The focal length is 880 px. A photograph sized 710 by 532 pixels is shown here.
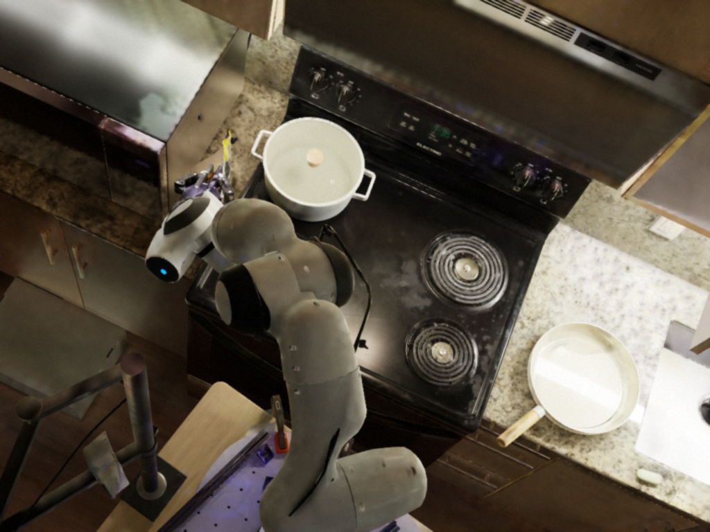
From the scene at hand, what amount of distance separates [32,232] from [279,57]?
82.8 cm

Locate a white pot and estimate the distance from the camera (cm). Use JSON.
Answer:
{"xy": [310, 216], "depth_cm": 214.5}

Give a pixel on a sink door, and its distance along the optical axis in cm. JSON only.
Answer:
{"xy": [577, 508], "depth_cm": 251.7}

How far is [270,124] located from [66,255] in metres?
0.686

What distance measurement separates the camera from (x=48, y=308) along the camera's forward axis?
2.778 metres

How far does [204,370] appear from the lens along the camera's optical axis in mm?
2503

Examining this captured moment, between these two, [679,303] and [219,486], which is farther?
[679,303]

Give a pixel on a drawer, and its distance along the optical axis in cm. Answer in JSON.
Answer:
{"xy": [457, 465], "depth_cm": 263.2}

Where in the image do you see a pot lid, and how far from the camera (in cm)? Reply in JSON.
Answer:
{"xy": [291, 158], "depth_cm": 212.4}

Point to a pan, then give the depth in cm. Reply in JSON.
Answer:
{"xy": [565, 374], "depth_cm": 221.8}

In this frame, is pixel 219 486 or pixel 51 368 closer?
pixel 219 486

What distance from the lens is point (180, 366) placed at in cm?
292.1

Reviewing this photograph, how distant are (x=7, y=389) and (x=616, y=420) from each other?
1.858m

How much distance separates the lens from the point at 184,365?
115.14 inches

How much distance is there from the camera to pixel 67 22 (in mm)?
1980

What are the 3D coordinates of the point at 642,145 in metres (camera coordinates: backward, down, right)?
(-1.458, -0.201, 0.477)

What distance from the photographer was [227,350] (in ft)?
7.429

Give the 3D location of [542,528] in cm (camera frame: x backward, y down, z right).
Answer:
(-291.2, 87.2, 62.1)

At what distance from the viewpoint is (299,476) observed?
125.7cm

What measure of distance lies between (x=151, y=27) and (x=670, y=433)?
1.684 meters

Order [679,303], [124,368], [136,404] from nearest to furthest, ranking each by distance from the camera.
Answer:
[124,368], [136,404], [679,303]

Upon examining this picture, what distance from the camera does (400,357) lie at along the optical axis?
2100 mm
